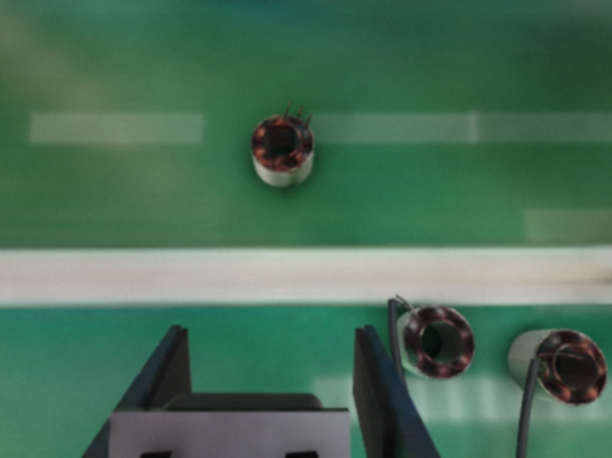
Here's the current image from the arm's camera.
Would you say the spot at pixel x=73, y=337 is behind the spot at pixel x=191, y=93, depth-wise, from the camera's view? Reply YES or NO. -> NO
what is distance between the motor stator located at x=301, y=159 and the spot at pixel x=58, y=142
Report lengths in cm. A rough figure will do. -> 20cm
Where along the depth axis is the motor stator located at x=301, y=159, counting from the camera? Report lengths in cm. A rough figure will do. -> 30cm
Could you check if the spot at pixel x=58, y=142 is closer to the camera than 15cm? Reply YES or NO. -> NO
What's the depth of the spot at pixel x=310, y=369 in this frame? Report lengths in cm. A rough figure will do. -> 29cm
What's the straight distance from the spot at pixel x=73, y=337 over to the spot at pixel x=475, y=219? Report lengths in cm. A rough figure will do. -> 30cm
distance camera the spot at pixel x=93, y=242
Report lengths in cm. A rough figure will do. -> 31cm
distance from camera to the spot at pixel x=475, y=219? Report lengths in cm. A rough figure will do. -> 32cm
